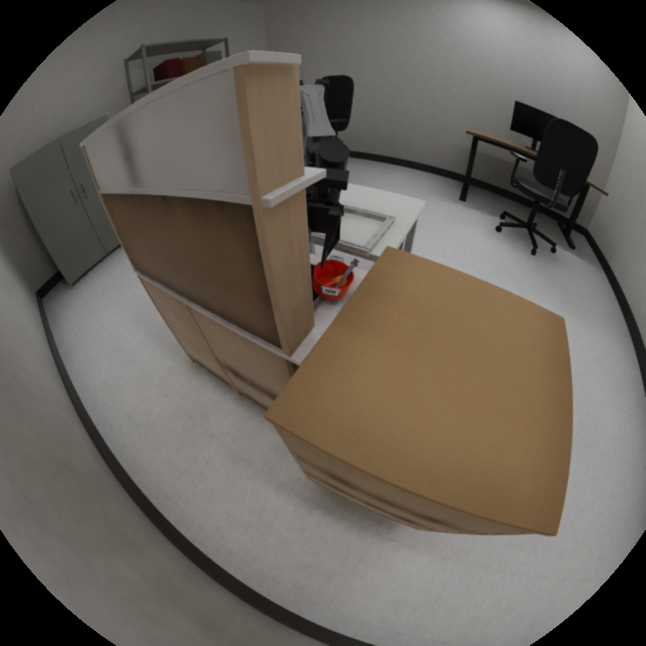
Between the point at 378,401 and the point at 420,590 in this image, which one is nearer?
the point at 378,401

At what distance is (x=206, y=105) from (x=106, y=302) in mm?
1803

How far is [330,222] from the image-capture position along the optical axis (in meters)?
0.444

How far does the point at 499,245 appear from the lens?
1.667m

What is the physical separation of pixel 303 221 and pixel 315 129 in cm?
31.4

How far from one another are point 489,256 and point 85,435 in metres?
2.448

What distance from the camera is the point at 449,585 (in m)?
0.467

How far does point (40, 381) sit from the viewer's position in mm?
605

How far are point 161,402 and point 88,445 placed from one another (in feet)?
1.239

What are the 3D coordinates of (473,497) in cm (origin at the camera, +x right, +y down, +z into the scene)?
(13.7, 16.0, 17.7)

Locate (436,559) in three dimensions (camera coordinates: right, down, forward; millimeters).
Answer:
(360, 747, 539)

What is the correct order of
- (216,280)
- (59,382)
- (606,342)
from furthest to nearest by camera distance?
(606,342), (59,382), (216,280)

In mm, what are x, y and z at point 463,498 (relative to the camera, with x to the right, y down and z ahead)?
(127, 159, 178)

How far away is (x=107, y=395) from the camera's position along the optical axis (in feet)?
3.067

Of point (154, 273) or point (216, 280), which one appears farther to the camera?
point (154, 273)

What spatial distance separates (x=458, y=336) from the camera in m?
0.299

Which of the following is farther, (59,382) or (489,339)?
(59,382)

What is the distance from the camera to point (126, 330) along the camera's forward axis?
1.200 m

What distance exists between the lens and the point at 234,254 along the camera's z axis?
34.7 cm

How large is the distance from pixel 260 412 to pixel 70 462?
2.295 feet

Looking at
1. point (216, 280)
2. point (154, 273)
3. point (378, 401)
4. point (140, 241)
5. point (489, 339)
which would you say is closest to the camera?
point (378, 401)

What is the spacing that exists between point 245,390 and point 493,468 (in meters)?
0.799

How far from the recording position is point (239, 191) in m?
0.256
